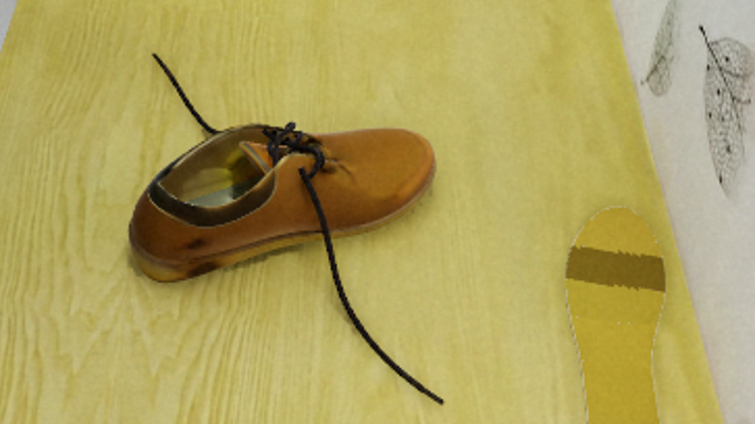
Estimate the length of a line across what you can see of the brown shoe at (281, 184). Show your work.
Real span ≈ 25.8 cm
Edges: (129, 224), (431, 145)
Span in pixels = √((431 - 129)² + (224 - 145)²) = 312 px
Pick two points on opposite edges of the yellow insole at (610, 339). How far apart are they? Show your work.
Real span ≈ 6.1 cm
Edges: (574, 339), (654, 339)
Span in pixels = 654 - 574 = 80 px
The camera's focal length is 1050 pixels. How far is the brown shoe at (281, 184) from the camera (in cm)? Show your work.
Distance = focal length × real span / span in pixels = 1050 × 25.8 / 312 = 86.8 cm
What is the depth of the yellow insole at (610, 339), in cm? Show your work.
Distance = focal length × real span / span in pixels = 1050 × 6.1 / 80 = 80.1 cm
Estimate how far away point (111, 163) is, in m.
0.91
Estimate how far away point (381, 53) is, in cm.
101.5
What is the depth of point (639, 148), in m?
0.94
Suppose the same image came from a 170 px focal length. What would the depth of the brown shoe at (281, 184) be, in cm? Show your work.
Distance = focal length × real span / span in pixels = 170 × 25.8 / 312 = 14.1 cm
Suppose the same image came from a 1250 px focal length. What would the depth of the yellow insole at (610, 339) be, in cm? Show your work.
Distance = focal length × real span / span in pixels = 1250 × 6.1 / 80 = 95.3 cm
